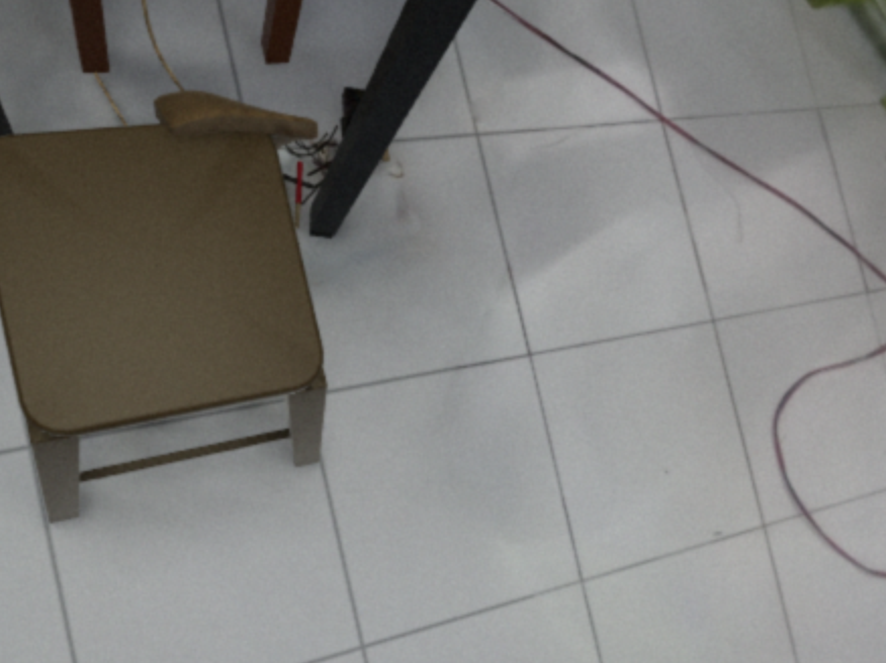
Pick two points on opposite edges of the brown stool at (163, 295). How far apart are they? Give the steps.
Actual size ≈ 26.6 cm
Opposite edges: (4, 330), (303, 266)
Size in the image = √((303 − 4)² + (330 − 266)²) = 306 px
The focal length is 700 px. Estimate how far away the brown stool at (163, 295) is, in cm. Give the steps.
Depth = focal length × actual size ÷ size in the image = 700 × 26.6 ÷ 306 = 60.8 cm
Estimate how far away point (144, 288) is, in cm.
62.3
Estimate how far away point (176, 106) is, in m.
0.642
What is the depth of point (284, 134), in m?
0.679
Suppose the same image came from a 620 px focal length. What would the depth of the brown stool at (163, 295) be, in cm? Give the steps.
Depth = focal length × actual size ÷ size in the image = 620 × 26.6 ÷ 306 = 53.9 cm
